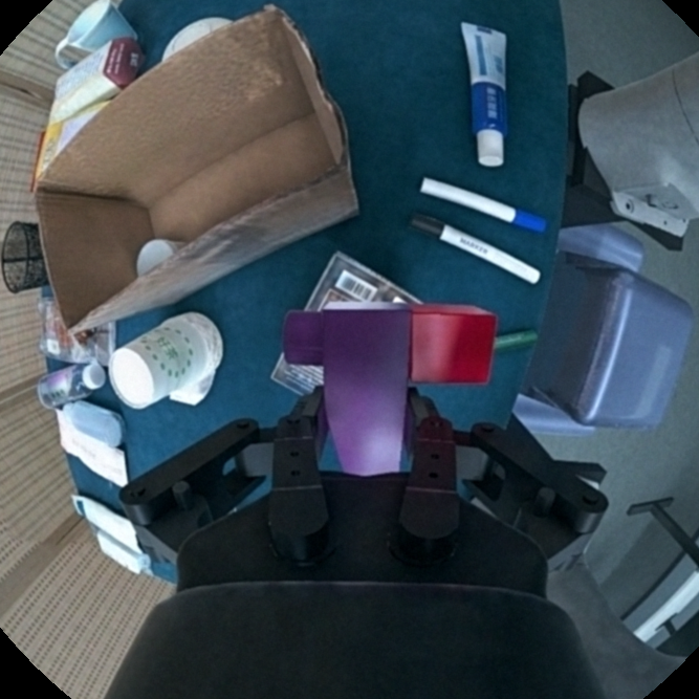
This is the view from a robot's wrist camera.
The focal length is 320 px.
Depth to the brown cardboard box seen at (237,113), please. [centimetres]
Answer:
About 20.9 centimetres.
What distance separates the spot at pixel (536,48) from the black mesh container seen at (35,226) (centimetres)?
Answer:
About 65.1 centimetres.
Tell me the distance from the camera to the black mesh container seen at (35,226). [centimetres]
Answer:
About 22.5 centimetres.
